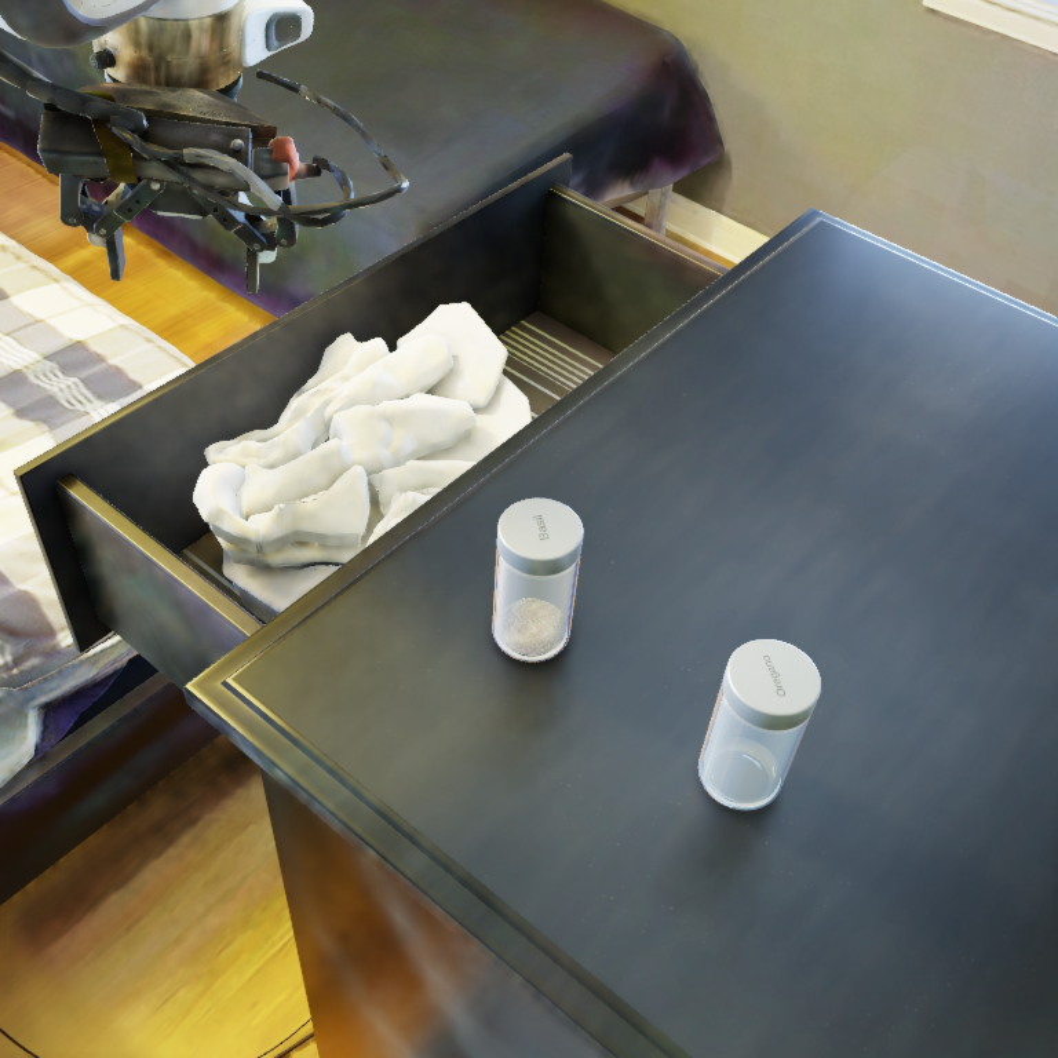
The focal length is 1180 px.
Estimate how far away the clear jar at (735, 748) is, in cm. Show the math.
True span ≈ 4.4 cm
Edge pixels: (705, 737), (789, 768)
Apparent span = √((789 − 705)² + (768 − 737)²) = 90 px
Depth = focal length × true span / apparent span = 1180 × 4.4 / 90 = 57.7 cm
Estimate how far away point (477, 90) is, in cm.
253.0
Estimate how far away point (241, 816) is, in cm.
189.6
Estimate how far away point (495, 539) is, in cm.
72.9
